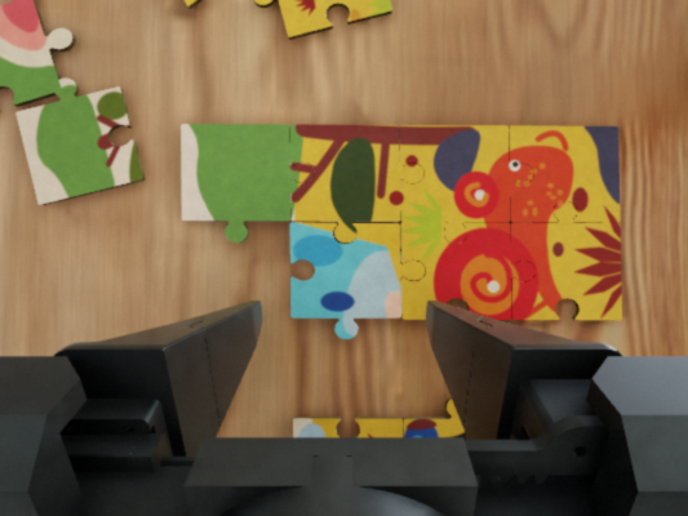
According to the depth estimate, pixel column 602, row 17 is 22.2 cm from the camera.
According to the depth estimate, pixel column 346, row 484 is 6.8 cm from the camera.
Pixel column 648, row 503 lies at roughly 7.5 cm from the camera.
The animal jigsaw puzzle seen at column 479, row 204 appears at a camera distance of 21.8 cm.
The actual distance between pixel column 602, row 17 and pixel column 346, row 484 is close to 26.6 cm.
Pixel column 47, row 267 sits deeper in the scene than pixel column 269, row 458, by 15.4 cm.
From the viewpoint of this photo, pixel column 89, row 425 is 10.1 cm away.
